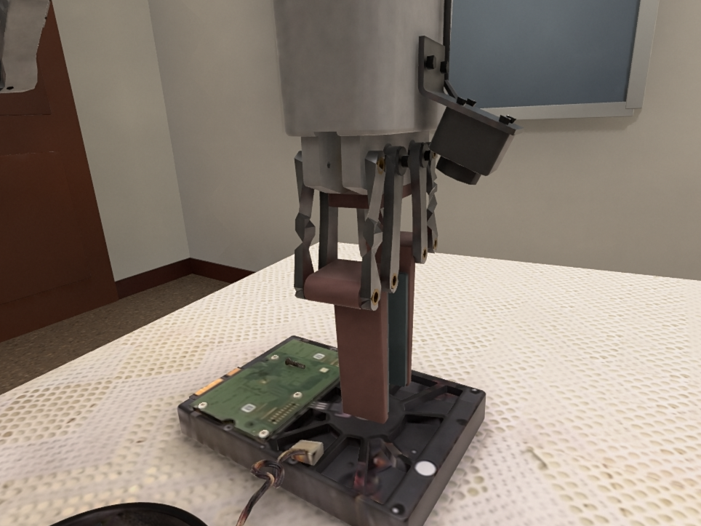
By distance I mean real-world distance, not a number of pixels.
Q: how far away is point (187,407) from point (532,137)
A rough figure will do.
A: 159 centimeters
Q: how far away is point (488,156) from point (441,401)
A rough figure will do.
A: 15 centimeters
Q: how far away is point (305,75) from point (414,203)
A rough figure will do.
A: 8 centimeters
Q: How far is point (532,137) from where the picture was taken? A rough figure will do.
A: 156 centimeters
